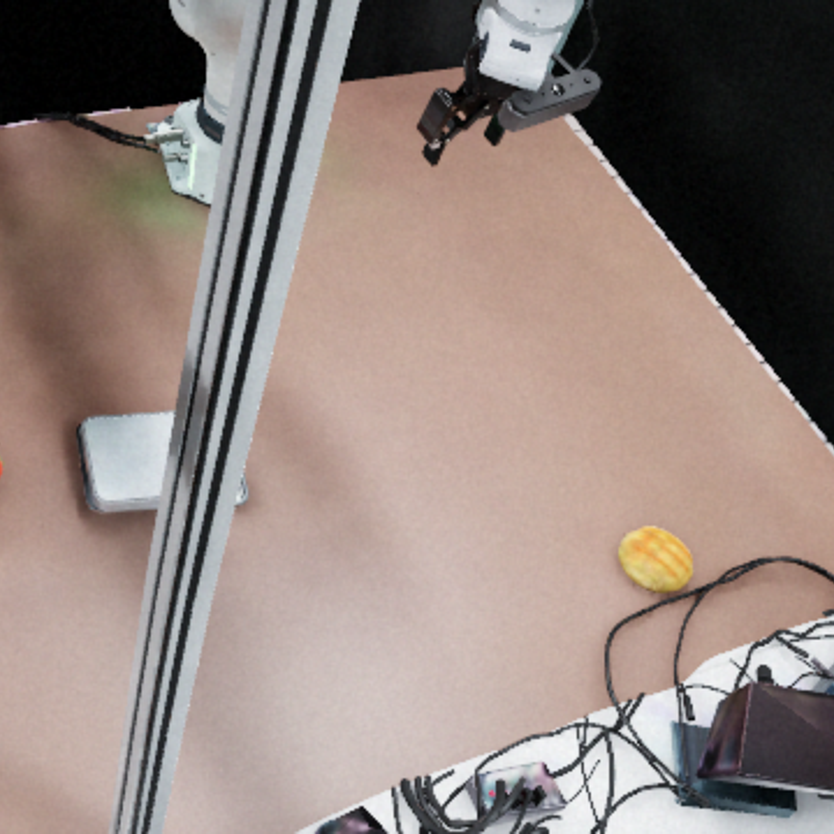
For a two-finger grasp, how wide is the bread at x=645, y=554?
=> Something like 0.10 m.
What is the distance between the camera and the bread at x=645, y=554?
=> The camera is 1.80 m from the bread at x=645, y=554.
